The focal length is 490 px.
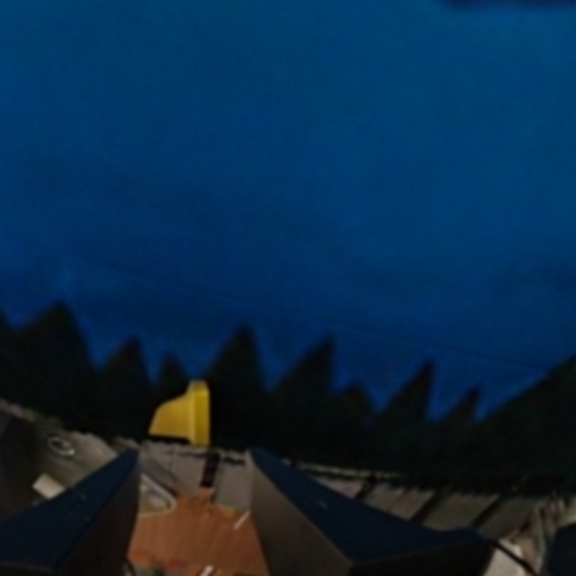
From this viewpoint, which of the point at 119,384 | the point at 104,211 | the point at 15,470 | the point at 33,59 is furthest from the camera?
the point at 15,470

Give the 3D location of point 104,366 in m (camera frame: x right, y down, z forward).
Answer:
(-0.070, 0.032, 0.180)

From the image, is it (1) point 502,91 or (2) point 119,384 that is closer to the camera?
(1) point 502,91

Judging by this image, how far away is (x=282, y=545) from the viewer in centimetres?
10.4

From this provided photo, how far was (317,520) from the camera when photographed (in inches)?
3.48

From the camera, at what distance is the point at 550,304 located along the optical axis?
16.1 cm

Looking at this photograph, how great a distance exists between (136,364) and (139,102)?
100 mm

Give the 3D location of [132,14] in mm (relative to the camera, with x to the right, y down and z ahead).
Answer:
(-38, -71, 109)

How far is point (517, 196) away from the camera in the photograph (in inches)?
5.38

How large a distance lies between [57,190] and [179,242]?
0.146ft

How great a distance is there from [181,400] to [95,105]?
11.1cm

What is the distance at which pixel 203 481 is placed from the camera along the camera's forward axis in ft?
0.86

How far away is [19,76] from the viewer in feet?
0.40

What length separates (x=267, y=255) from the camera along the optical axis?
15.5 cm

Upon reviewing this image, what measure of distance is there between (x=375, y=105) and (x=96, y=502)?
11.7cm

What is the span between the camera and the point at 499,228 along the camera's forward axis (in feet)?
0.47

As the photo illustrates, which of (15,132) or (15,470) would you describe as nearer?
(15,132)

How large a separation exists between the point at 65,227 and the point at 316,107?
0.303 ft

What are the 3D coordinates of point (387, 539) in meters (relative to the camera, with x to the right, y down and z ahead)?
(0.019, 0.044, 0.079)

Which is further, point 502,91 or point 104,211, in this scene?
point 104,211

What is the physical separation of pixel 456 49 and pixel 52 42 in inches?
4.35

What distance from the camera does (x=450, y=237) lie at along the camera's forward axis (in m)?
0.15

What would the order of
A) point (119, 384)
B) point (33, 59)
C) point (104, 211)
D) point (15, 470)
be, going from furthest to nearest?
point (15, 470) > point (119, 384) > point (104, 211) > point (33, 59)
